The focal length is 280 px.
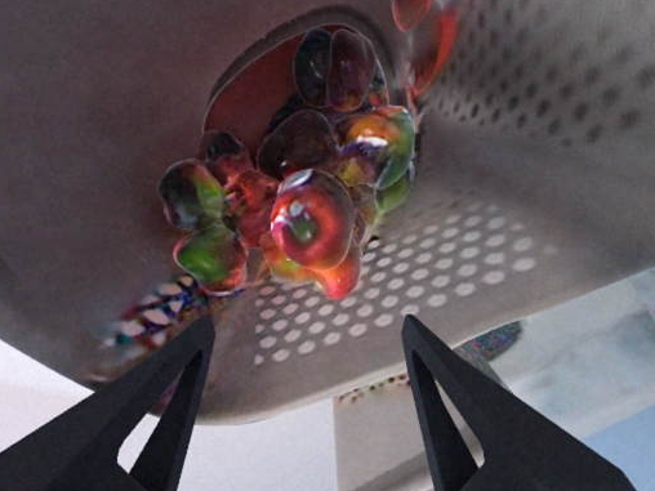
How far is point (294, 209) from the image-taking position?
189 millimetres

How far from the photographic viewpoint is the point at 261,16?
31.6 cm

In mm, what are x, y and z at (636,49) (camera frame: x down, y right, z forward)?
(-130, 204, 192)

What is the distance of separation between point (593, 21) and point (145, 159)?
0.39m

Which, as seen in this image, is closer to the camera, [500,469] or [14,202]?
[500,469]

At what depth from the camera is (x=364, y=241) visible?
356 millimetres

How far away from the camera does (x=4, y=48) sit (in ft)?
0.38

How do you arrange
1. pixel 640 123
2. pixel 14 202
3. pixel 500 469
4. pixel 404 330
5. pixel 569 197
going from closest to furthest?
1. pixel 500 469
2. pixel 404 330
3. pixel 14 202
4. pixel 640 123
5. pixel 569 197

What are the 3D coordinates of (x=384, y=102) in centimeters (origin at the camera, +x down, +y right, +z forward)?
(-22.1, 8.7, 43.0)

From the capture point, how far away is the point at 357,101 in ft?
0.84

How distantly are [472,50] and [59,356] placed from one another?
45.3 centimetres

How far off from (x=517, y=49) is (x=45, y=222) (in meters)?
0.41

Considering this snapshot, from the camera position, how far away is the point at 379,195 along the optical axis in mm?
356

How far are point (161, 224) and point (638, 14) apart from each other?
1.314 ft

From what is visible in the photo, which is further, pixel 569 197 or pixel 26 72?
pixel 569 197

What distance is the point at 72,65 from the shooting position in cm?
15.6

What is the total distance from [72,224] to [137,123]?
0.12 m

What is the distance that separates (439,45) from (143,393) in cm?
43.9

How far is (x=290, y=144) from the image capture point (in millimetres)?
284

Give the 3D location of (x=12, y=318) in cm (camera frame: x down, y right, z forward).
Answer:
(4.0, -17.3, 14.5)

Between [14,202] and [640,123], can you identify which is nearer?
[14,202]

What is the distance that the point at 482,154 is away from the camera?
344 mm

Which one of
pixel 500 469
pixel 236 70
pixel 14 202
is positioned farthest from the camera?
pixel 236 70
